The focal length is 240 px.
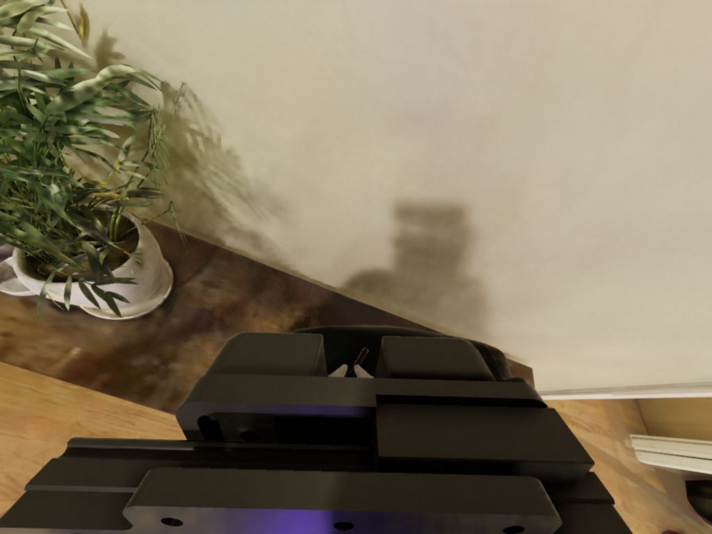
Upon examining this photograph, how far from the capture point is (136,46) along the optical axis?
0.981 ft

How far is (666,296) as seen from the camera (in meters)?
0.40

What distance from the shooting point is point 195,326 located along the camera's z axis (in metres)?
0.52

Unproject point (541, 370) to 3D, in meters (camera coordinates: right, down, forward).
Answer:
(0.615, 0.344, 0.792)

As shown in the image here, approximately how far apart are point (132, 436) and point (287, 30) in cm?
141.2

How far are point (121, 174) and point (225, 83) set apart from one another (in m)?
0.40

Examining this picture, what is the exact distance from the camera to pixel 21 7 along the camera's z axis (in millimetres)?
240

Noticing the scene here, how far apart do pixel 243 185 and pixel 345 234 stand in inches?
8.34

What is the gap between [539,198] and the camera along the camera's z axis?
322 millimetres

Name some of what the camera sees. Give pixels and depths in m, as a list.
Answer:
- green potted plant (74,269): 0.380 m

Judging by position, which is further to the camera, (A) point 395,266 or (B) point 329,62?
(A) point 395,266

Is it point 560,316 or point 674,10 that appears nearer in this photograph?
point 674,10

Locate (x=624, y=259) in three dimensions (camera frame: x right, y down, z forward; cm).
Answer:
(40.8, -1.1, 36.4)

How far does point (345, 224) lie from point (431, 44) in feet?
0.92

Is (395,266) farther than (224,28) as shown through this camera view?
Yes

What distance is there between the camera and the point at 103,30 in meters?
0.29

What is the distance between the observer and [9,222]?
0.33 m

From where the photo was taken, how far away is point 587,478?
35 millimetres
